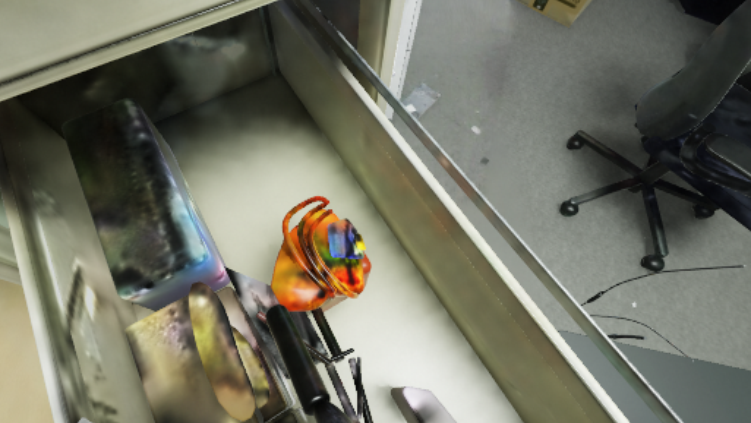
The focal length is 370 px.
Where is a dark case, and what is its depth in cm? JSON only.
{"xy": [101, 147], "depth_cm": 39.0}
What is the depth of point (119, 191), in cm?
36.8
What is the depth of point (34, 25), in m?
0.173
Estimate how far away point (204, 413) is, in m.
0.282
